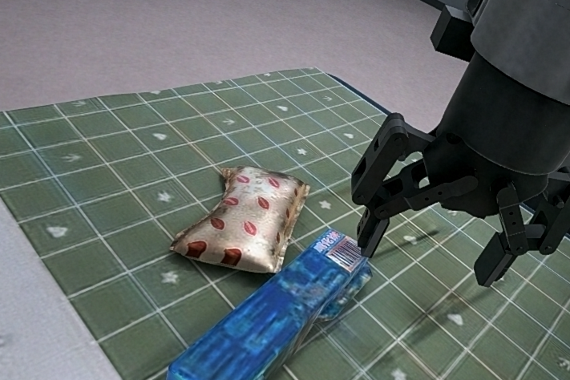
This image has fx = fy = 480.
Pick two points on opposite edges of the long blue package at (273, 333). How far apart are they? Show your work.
Physical span ≈ 5.9 cm
Edges: (245, 300), (292, 355)
Span in the image = √((292 − 245)² + (355 − 300)²) = 72 px
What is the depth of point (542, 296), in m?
0.555
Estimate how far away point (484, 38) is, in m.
0.254
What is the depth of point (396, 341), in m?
0.442
